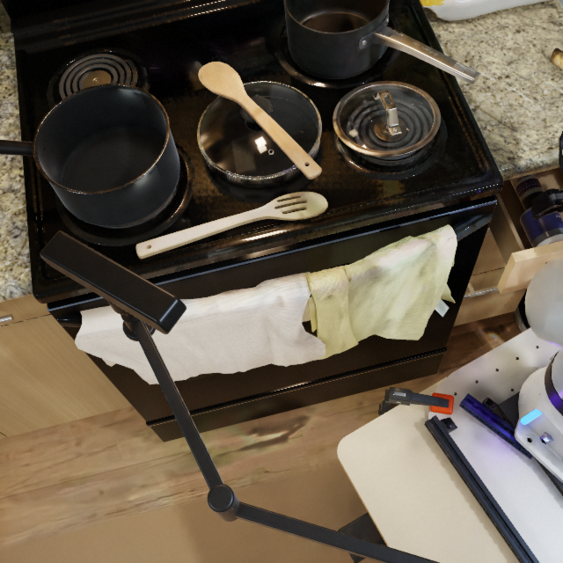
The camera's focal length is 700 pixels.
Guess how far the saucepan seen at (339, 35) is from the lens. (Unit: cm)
112.2 cm

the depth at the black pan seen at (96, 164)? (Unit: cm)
116.9 cm

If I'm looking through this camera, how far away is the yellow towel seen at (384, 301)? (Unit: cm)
124.4 cm

